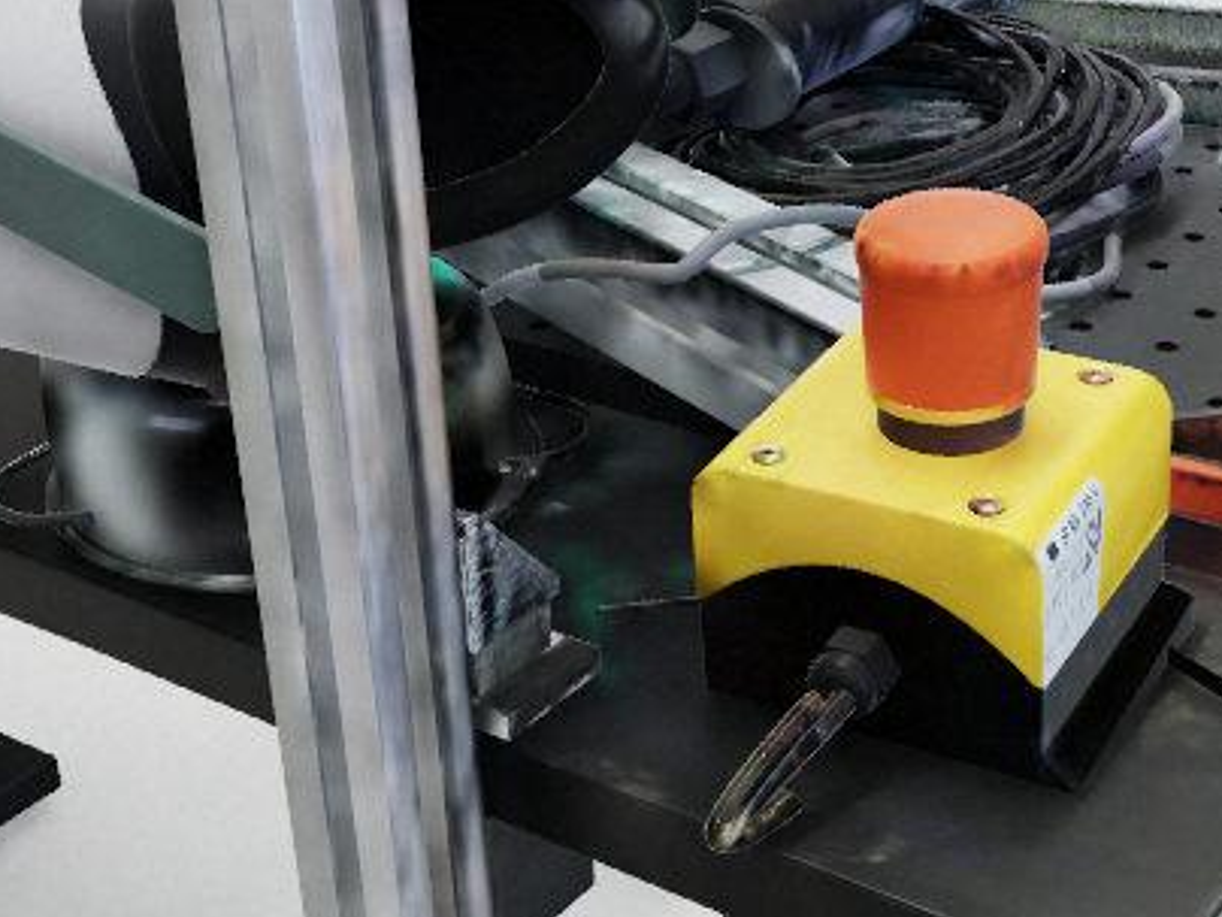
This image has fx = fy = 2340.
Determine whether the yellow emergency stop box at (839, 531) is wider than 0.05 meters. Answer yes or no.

Yes.

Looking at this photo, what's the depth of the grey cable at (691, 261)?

0.557 meters.

